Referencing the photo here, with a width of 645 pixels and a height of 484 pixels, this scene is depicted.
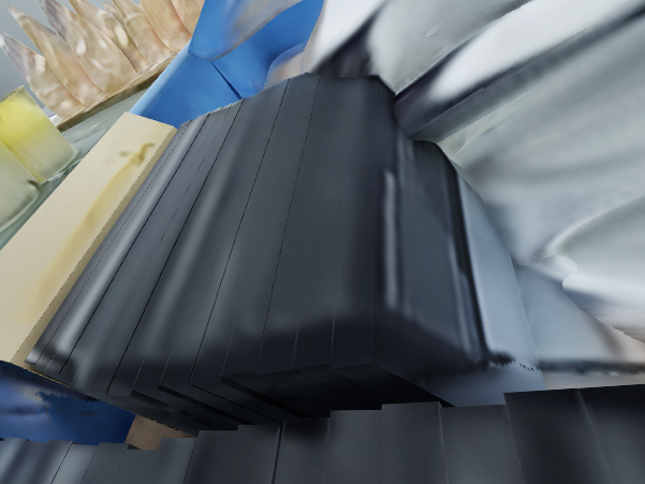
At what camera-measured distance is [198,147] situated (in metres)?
0.105

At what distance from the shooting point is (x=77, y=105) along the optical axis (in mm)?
547

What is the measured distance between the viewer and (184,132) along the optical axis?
0.120 meters

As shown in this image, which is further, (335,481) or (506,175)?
(506,175)

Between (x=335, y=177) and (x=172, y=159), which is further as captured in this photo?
(x=172, y=159)

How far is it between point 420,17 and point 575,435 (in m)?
0.074

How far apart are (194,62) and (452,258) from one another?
0.164m

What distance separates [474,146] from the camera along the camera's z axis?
0.089 m

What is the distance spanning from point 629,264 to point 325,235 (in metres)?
0.061

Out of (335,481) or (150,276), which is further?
(150,276)

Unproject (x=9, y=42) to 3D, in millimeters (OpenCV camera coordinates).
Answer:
(-446, -283, 484)

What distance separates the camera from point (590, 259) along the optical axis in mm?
85

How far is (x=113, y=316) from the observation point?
0.224 feet

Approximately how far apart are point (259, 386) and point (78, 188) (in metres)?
0.088

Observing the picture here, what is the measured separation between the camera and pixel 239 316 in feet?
0.188

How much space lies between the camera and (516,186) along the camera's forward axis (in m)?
0.090

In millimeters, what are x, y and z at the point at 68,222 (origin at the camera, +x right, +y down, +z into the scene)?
(-70, -5, 95)

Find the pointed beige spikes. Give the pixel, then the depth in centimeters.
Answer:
(154, 29), 49.2 centimeters
